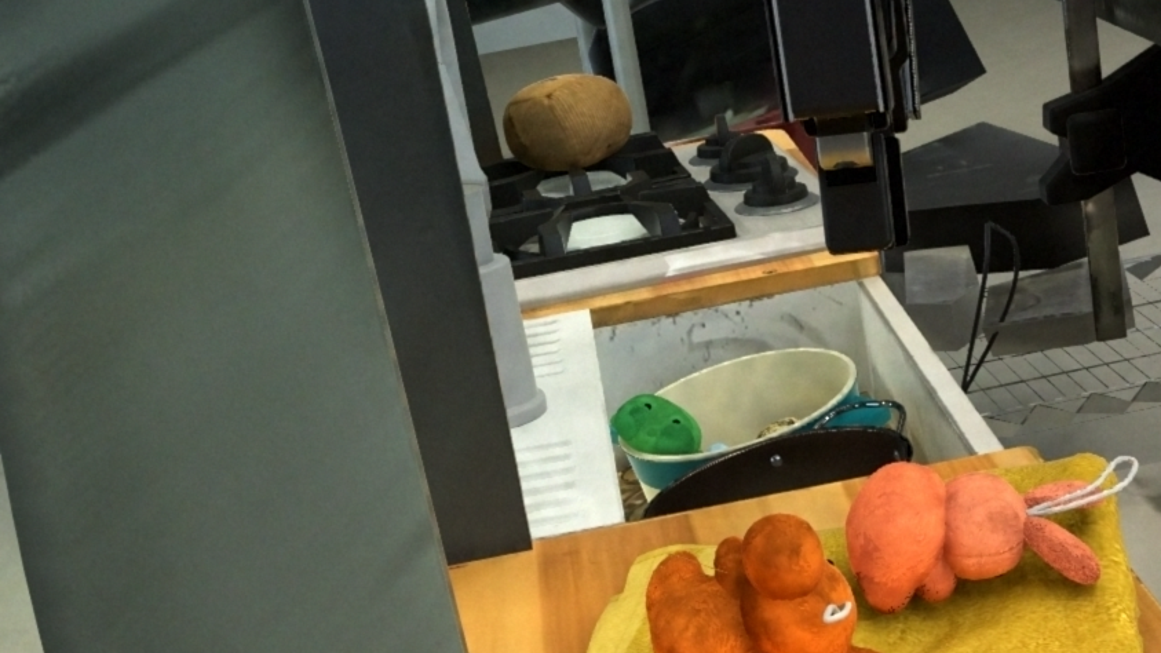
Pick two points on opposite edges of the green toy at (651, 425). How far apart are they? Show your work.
True size ≈ 4.2 cm
Opposite edges: (611, 425), (698, 425)
Apparent size = 698 − 611 = 87 px
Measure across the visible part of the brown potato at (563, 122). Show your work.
True size ≈ 8.3 cm
Opposite edges: (504, 134), (630, 109)
Apparent size = √((630 − 504)² + (134 − 109)²) = 128 px
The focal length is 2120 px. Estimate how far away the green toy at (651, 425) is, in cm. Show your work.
Depth = focal length × true size / apparent size = 2120 × 4.2 / 87 = 102.3 cm
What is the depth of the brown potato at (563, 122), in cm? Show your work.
Depth = focal length × true size / apparent size = 2120 × 8.3 / 128 = 137.5 cm
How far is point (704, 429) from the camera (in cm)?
110.2
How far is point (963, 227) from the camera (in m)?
2.120
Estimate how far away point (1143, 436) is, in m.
2.427
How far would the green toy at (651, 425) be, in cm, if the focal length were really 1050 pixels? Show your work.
Depth = focal length × true size / apparent size = 1050 × 4.2 / 87 = 50.7 cm
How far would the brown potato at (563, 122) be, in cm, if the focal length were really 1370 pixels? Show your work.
Depth = focal length × true size / apparent size = 1370 × 8.3 / 128 = 88.8 cm
